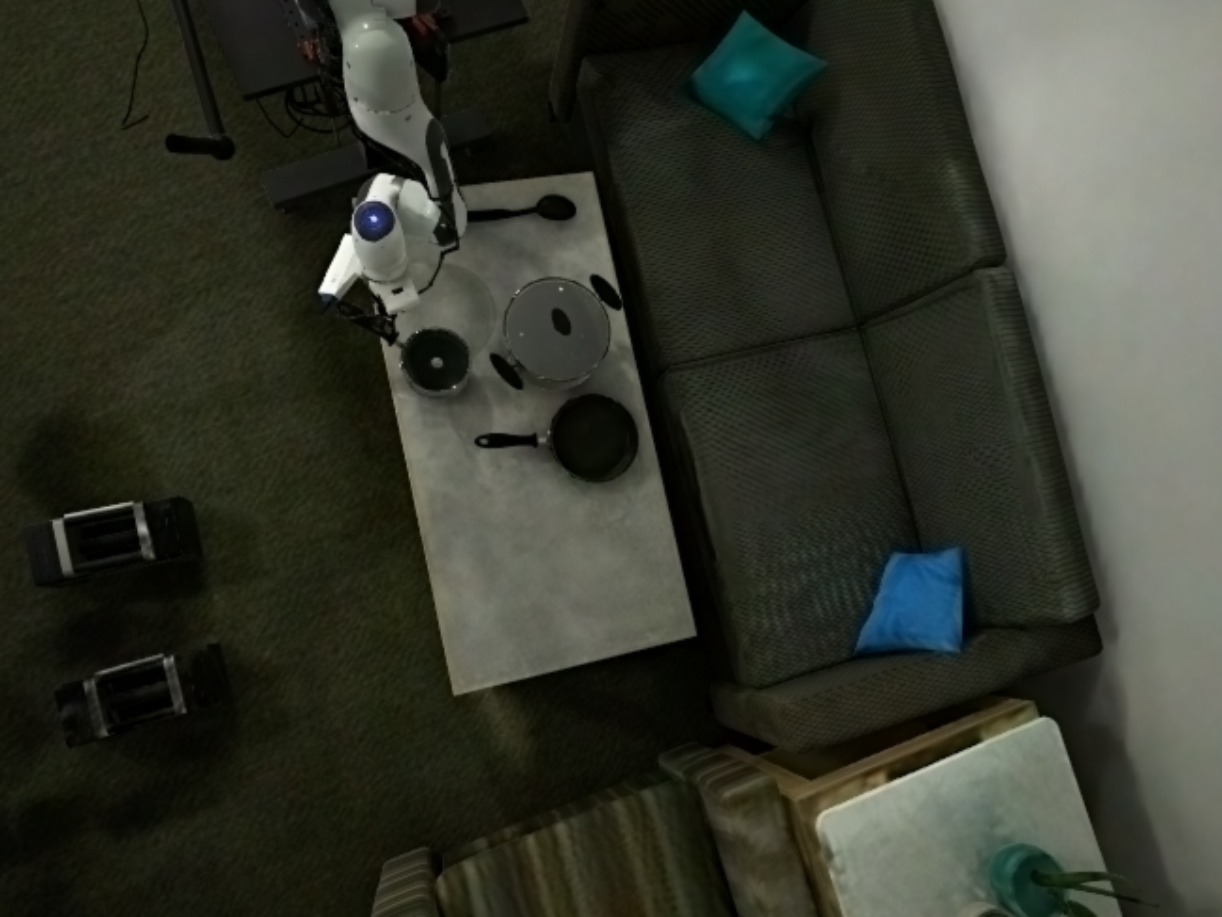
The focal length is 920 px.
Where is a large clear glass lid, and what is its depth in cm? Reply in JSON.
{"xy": [569, 341], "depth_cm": 197.7}
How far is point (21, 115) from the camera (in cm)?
232.2
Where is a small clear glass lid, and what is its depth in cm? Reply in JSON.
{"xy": [443, 354], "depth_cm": 198.7}
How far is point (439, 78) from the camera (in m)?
1.917
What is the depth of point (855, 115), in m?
2.201
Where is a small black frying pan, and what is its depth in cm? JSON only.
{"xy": [575, 439], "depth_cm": 208.5}
